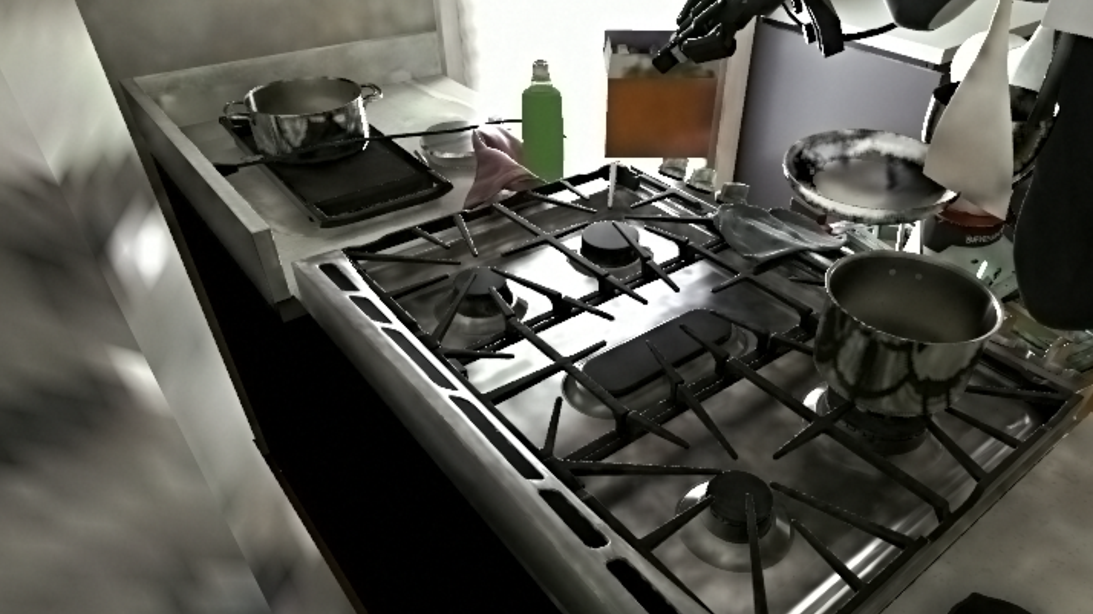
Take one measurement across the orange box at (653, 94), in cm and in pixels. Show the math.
Real size ~ 14.2 cm
Edge pixels: (601, 93), (716, 96)
Size in pixels = sqrt((716 - 601)**2 + (96 - 93)**2) = 115 px
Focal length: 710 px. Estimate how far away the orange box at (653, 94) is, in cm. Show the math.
Distance from the camera = focal length * real size / size in pixels = 710 * 14.2 / 115 = 87.7 cm
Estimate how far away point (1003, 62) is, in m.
0.26
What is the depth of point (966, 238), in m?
1.11
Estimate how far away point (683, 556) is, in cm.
67.7
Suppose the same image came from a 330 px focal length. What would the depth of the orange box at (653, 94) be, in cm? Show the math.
Distance from the camera = focal length * real size / size in pixels = 330 * 14.2 / 115 = 40.7 cm
